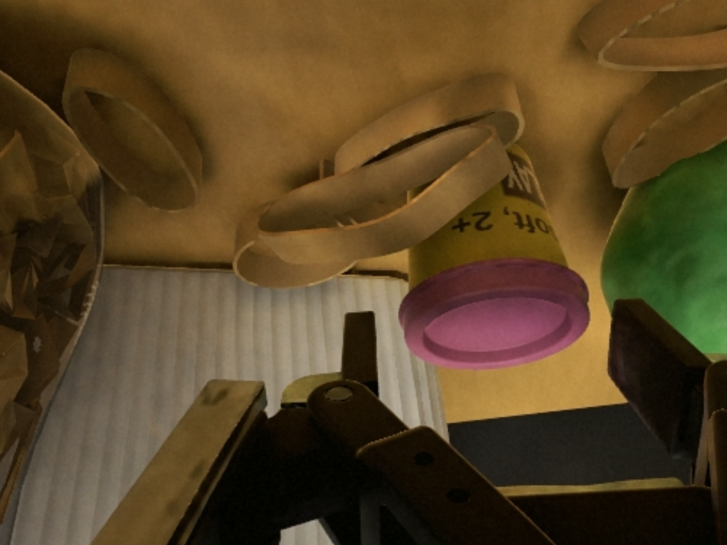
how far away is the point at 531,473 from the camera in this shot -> 46.3cm
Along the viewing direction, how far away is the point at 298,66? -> 16.7cm
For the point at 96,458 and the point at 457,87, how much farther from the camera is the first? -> 2.9cm
